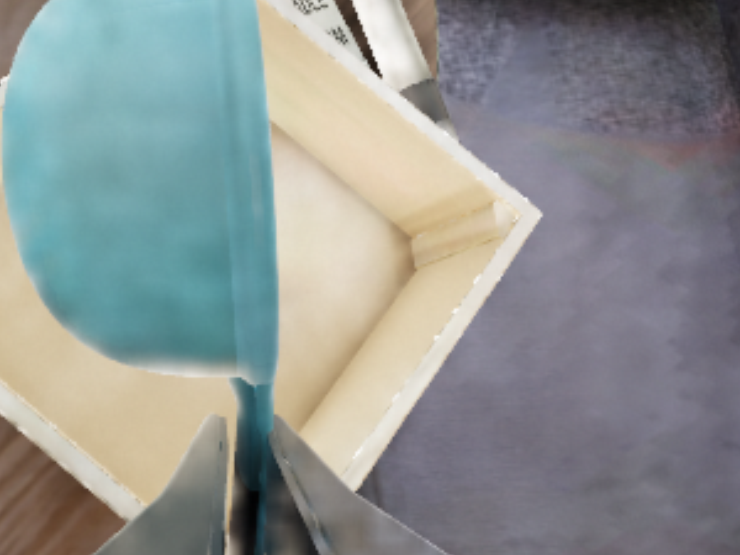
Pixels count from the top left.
Depth comparison of the teal scooper located at (107, 218) and point (494, 75): the farther is point (494, 75).
Between point (218, 55) and point (731, 388), the lens is nearest to point (218, 55).
The camera depth at point (87, 196) is 3 in.
The distance from point (494, 75) to point (218, 55) is 41 in.
Point (30, 43) sits 4 in from the camera.
The distance from the camera to point (144, 205) comes out to 3 in.
The estimated depth of point (70, 275) from the camera is 4 in.
